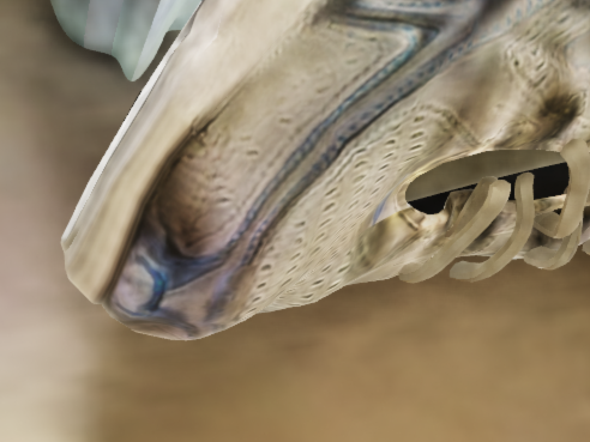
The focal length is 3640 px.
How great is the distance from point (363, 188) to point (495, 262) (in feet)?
0.173

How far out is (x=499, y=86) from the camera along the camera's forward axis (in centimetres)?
74.3

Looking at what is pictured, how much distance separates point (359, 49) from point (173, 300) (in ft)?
0.202

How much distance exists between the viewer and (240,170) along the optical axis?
0.710 m

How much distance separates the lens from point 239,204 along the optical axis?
0.711m

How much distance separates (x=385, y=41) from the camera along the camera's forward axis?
2.358 feet

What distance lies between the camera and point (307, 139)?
28.18 inches

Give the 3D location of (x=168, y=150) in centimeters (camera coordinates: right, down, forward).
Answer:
(-2.5, -1.4, 70.8)

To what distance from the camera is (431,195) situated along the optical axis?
817 mm

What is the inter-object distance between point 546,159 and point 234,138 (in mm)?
104

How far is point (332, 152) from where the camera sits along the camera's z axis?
28.34 inches

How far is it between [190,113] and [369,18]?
42mm

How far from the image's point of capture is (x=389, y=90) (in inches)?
28.37

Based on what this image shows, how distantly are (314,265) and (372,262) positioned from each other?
0.085 feet

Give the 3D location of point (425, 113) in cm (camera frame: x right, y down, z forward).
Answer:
(2.6, -2.2, 73.1)

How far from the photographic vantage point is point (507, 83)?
74.4 centimetres

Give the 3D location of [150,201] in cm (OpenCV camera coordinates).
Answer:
(-2.8, -0.4, 71.0)

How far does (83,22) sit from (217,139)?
0.398 ft
